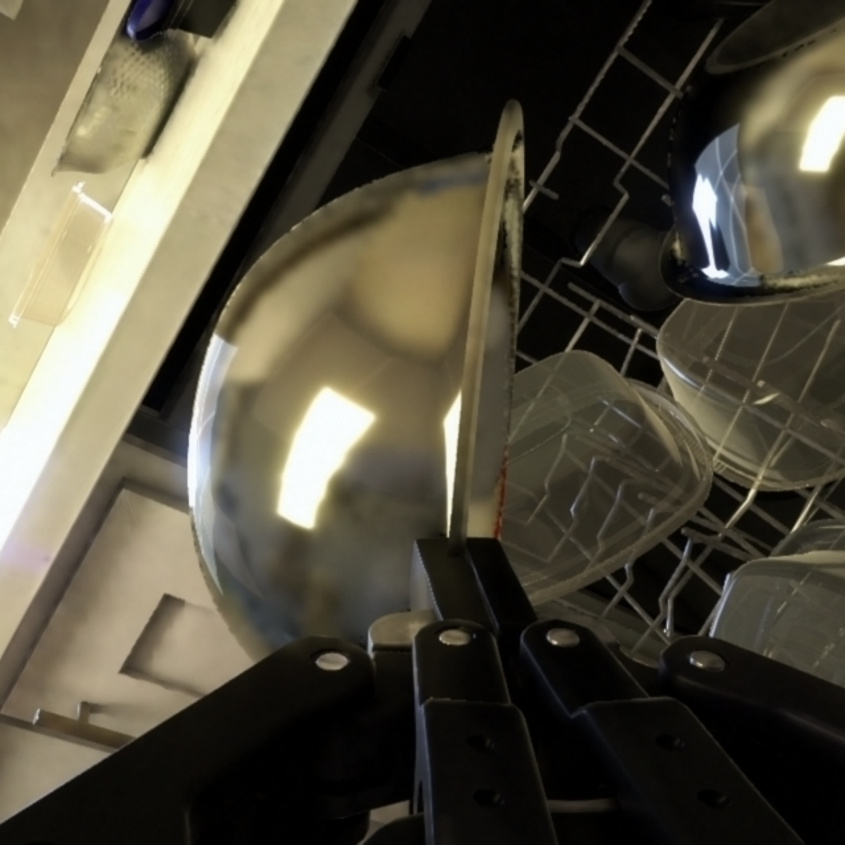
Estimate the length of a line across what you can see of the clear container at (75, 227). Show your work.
True span: about 15.9 cm
Edges: (37, 322), (95, 202)
Apparent span = sqrt((95 - 37)^2 + (322 - 202)^2) = 133 px
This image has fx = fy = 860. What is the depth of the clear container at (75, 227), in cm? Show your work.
Distance = focal length * true span / apparent span = 860 * 15.9 / 133 = 102.8 cm
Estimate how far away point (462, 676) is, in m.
0.113
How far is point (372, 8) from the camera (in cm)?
57.4
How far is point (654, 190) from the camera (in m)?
1.257
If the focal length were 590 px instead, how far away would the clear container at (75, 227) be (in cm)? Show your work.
Distance = focal length * true span / apparent span = 590 * 15.9 / 133 = 70.5 cm
